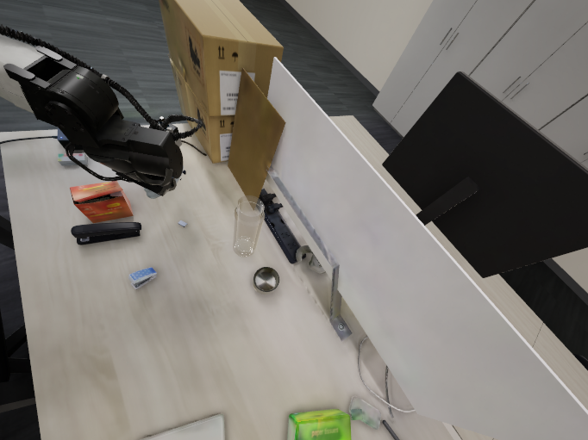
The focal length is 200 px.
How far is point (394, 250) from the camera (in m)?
0.335
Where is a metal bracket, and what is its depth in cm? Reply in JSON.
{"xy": [338, 320], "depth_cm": 57.7}
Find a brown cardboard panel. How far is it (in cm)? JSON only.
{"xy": [256, 131], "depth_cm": 53.0}
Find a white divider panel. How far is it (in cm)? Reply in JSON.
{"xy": [447, 367], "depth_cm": 33.2}
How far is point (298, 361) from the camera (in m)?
0.501
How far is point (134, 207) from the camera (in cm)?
56.0
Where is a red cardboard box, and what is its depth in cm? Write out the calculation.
Position in the image: (83, 191)
Endpoints: (98, 183), (105, 221)
Size in the image = sqrt((105 - 98)**2 + (221 - 183)**2) = 39 px
Real size ~ 9.6 cm
Depth = focal length * real size / size in the image = 200 * 9.6 / 39 = 49.2 cm
